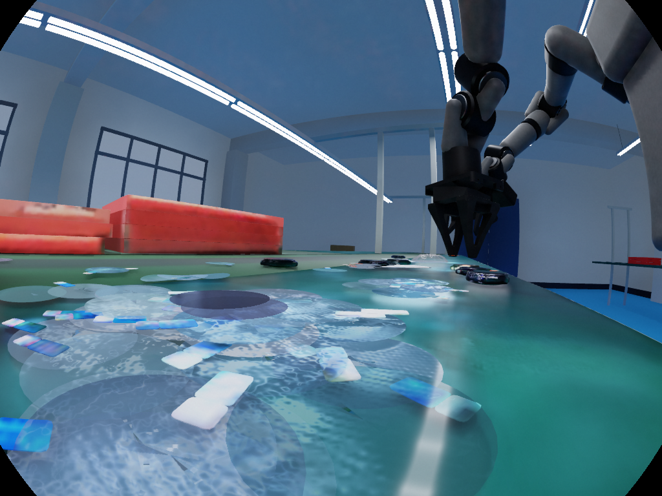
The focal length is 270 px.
How far from the camera would you say the surface at (599, 332) is in cm?
=> 7 centimeters
How far back is the surface at (54, 210) relative to the peeled film at (214, 329), as seen by the camera in cm?
=> 23 centimeters
How far apart, point to point, are the peeled film at (214, 329) and the red tray at (139, 243) in cm?
=> 51 centimeters
Which of the surface at (575, 318) or the red tray at (139, 243) is the shorter distance from the camera?
=> the surface at (575, 318)
Tell me the distance between the camera and the surface at (192, 228). Report lengths in cm.
=> 55 centimeters
Find the distance between the surface at (53, 305) and the camera. Report lengths in cm.
=> 7 centimeters
How far back is the surface at (309, 142) relative to the surface at (505, 86), as seen by the camera in cm?
=> 181 centimeters
